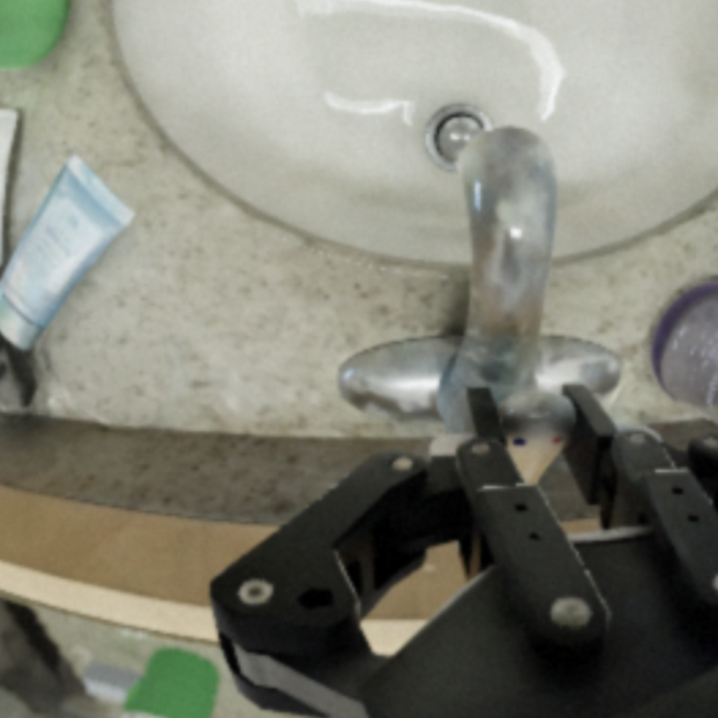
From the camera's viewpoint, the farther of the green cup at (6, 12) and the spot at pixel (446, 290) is the spot at pixel (446, 290).
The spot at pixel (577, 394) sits 6.0 inches from the camera.
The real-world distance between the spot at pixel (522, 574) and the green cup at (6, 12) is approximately 11.2 inches.
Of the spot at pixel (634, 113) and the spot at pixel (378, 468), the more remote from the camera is the spot at pixel (634, 113).
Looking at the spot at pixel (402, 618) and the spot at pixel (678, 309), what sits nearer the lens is the spot at pixel (402, 618).
